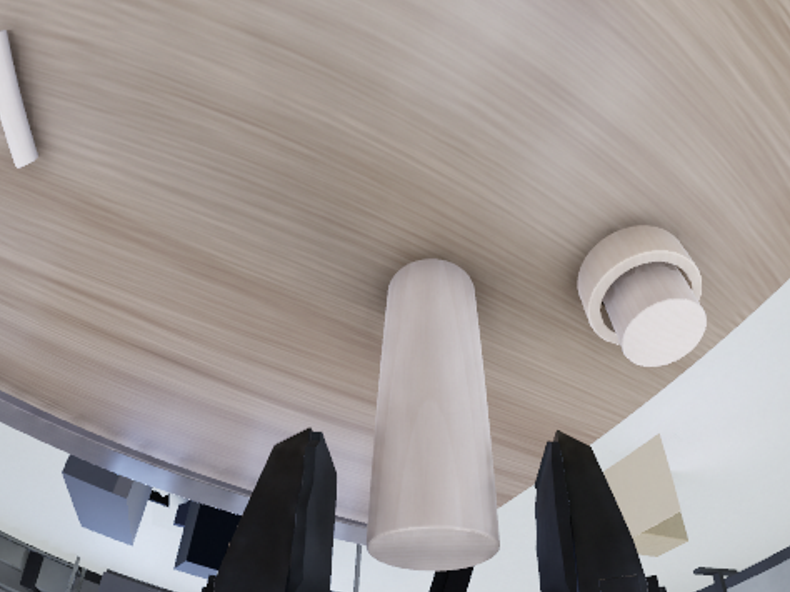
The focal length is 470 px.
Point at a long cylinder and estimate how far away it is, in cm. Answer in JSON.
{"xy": [415, 511], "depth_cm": 9.0}
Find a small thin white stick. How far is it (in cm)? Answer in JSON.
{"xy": [20, 125], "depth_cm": 9.7}
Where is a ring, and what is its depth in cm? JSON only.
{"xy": [654, 249], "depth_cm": 12.9}
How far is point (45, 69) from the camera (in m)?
0.091
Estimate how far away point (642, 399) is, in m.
0.205
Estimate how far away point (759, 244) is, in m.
0.142
